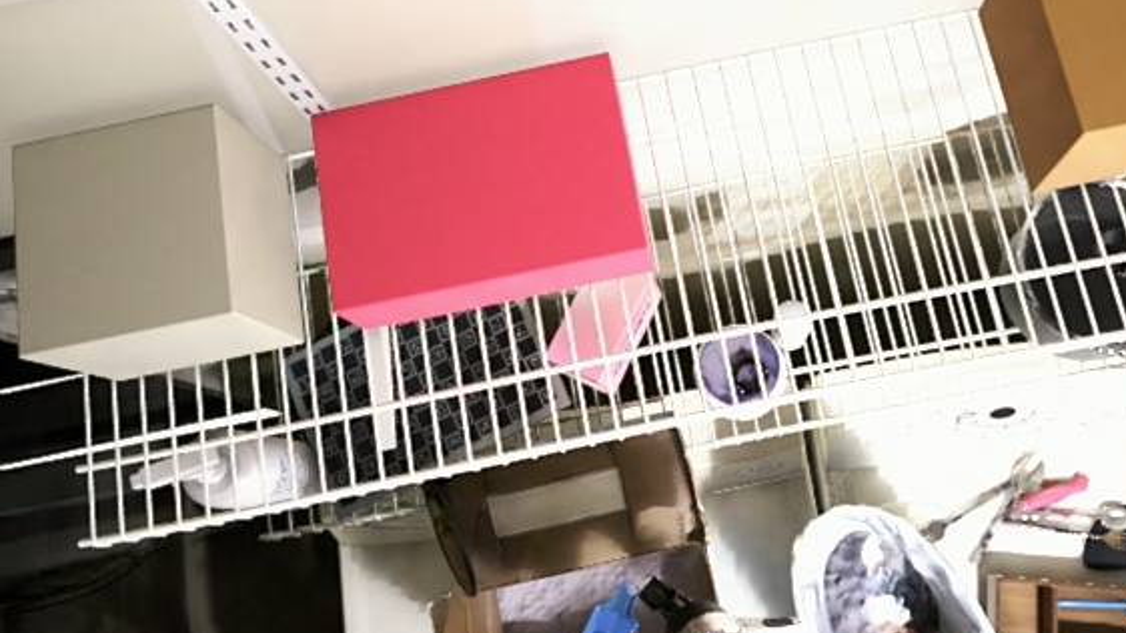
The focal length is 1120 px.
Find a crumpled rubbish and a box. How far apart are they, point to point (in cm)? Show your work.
Crumpled rubbish: pixel (874, 581), depth ≈ 144.0 cm
Box: pixel (403, 239), depth ≈ 91.2 cm
Difference across the image ≈ 67.1 cm
Depth difference = 144.0 - 91.2 = 52.8 cm
Distance = √(difference across the image² + depth difference²) = √(67.1² + 52.8²) = 85.4 cm
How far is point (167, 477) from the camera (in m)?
1.063
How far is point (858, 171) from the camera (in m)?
1.467
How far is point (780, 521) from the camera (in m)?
1.568
